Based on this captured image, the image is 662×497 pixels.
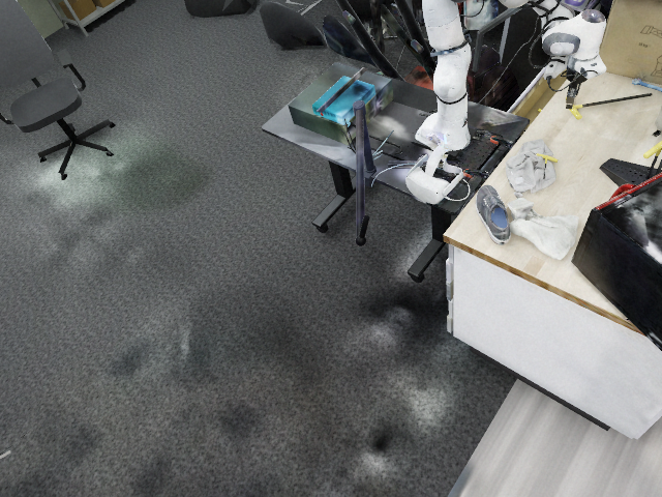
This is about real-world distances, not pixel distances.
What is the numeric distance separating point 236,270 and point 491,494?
1.706m

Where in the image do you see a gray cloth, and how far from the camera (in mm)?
(527,172), 1678 mm

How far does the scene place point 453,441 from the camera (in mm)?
2067

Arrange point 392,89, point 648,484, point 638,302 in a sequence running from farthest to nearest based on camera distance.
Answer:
point 392,89 → point 648,484 → point 638,302

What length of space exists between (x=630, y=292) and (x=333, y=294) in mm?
1545

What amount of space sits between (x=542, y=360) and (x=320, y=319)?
1089mm

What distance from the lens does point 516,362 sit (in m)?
2.038

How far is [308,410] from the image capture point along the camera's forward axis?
2263 mm

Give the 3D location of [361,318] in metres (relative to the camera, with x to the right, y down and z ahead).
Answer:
(0.155, 0.355, 2.497)

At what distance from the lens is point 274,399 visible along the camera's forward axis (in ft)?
7.633

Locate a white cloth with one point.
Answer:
[558,241]

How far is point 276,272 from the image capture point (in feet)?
9.092

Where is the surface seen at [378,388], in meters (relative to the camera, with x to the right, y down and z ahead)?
(0.217, 0.646, 2.263)

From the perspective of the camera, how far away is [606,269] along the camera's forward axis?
1.324 meters

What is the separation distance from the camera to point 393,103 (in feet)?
7.443

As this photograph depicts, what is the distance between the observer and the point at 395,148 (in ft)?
6.840

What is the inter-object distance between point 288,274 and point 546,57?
192.7cm

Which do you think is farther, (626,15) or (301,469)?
(301,469)

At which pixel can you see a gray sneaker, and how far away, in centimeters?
(485,206), 161.7 centimeters

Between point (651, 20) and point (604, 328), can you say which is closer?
point (604, 328)
